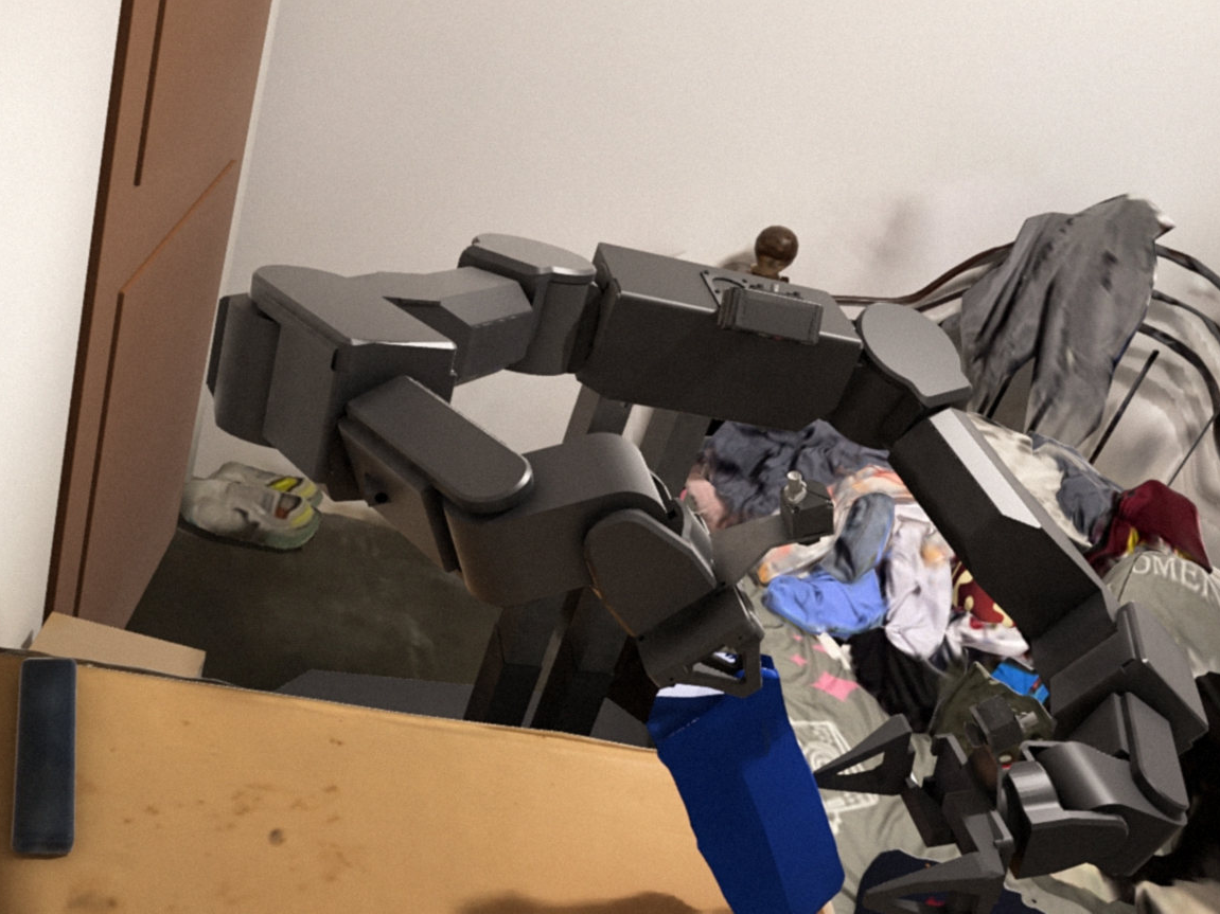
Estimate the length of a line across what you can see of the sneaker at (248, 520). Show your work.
Actual size ≈ 10.8 cm
Edge pixels: (244, 541), (255, 487)
Size in pixels = √((255 - 244)² + (541 - 487)²) = 55 px
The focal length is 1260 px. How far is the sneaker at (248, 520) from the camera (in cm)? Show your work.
Distance = focal length · actual size / size in pixels = 1260 · 10.8 / 55 = 247.4 cm
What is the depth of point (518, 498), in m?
0.65
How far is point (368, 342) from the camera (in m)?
0.74
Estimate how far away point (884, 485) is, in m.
2.05
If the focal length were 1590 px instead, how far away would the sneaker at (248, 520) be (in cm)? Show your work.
Distance = focal length · actual size / size in pixels = 1590 · 10.8 / 55 = 312.2 cm
